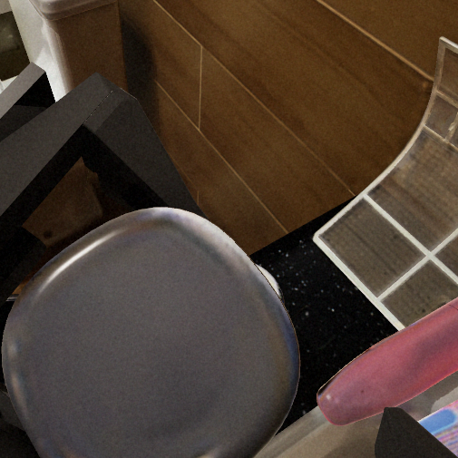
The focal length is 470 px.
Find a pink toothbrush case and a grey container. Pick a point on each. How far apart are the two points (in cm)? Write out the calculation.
Pink toothbrush case: pixel (347, 399), depth ≈ 26.0 cm
Grey container: pixel (114, 380), depth ≈ 9.9 cm
Difference in the image plane ≈ 12.8 cm
Depth difference = 26.0 - 9.9 = 16.1 cm
Distance = √(difference in the image plane² + depth difference²) = √(12.8² + 16.1²) = 20.6 cm
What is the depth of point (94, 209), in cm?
143.4
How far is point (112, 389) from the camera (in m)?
0.099
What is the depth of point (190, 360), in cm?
10.1
